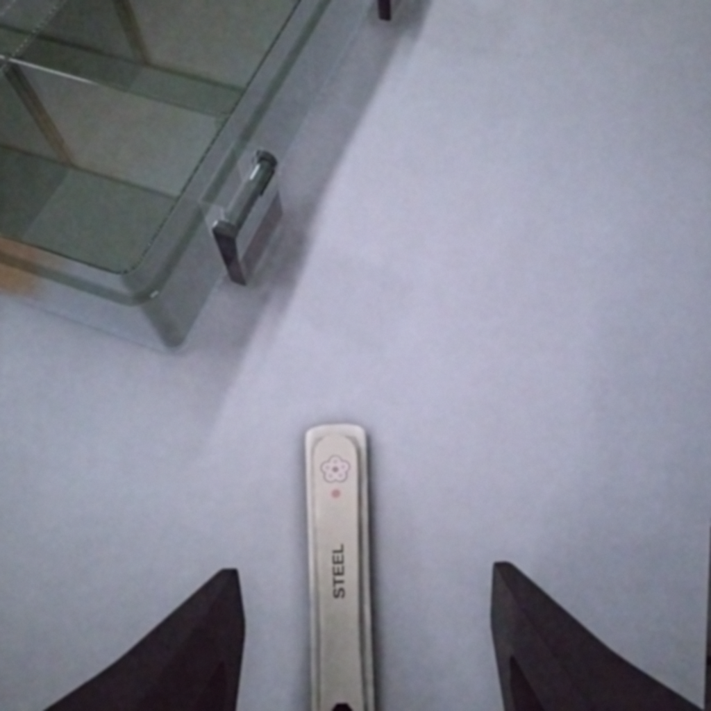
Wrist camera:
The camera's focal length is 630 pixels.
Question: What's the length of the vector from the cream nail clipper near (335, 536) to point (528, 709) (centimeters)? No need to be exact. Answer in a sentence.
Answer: That's roughly 6 cm.

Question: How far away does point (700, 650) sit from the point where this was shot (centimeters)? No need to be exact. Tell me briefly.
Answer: 14 cm or so.

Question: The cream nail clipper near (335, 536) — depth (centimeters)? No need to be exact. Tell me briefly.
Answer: Looks like 14 cm.

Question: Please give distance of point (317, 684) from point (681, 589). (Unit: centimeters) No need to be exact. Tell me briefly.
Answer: Looks like 8 cm.

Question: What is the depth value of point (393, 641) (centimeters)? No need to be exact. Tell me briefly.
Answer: Estimated at 14 cm.

